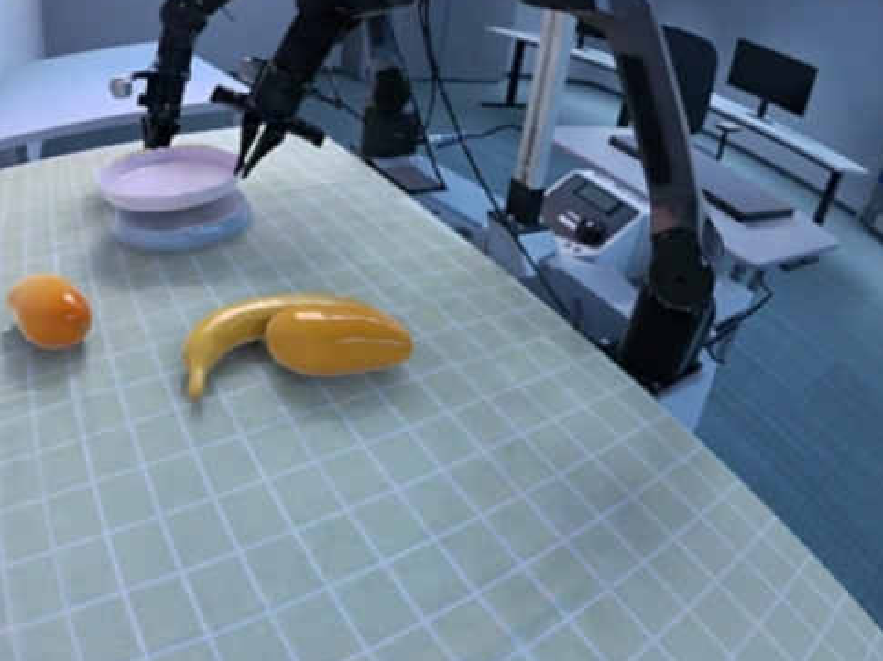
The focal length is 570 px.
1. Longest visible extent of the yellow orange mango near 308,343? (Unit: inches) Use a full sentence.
Taking its longest dimension, the yellow orange mango near 308,343 measures about 4.9 in.
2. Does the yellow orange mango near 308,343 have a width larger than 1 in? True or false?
true
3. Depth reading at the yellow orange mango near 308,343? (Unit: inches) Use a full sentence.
The yellow orange mango near 308,343 is at a depth of 17.2 in.
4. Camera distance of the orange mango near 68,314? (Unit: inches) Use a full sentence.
By my estimate, the orange mango near 68,314 is 17.1 in from the camera.
